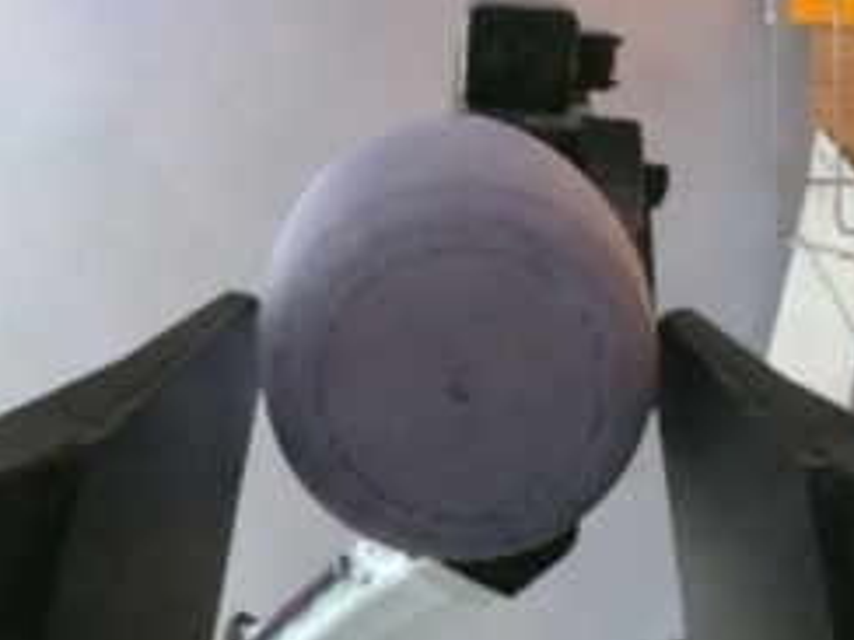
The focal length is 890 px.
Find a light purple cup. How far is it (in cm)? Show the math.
Position in the image: (386, 337)
Opposite edges: (259, 335), (654, 335)
Apparent span = 654 - 259 = 395 px
True span ~ 5.3 cm
Depth = focal length * true span / apparent span = 890 * 5.3 / 395 = 11.9 cm
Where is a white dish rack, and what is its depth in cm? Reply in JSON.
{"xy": [782, 82], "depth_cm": 47.9}
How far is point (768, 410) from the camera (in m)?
0.098
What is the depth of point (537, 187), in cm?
11.9
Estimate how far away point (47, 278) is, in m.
0.775
